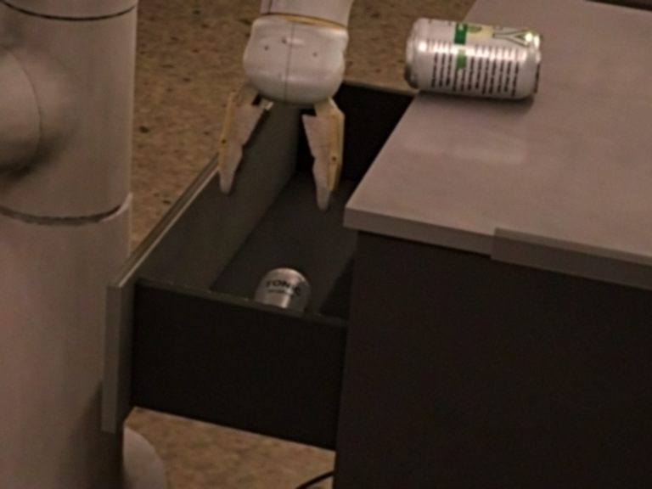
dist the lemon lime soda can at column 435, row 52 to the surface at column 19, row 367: 0.58m
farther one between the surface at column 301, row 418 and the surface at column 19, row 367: the surface at column 19, row 367
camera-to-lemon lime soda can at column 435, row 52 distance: 1.64m
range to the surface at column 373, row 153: 2.04m
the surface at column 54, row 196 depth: 1.82m
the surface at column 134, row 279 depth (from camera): 1.57m
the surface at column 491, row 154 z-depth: 1.56m
